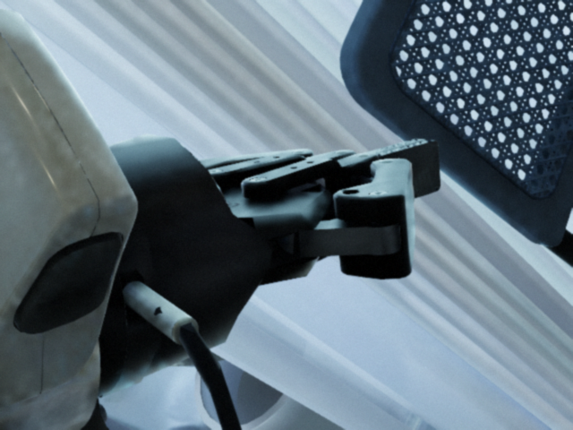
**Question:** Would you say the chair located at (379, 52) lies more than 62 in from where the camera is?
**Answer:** no

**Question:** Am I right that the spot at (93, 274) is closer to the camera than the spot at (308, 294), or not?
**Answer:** yes

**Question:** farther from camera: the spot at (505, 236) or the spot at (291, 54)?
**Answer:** the spot at (505, 236)

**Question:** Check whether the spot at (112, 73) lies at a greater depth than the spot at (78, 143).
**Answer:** yes

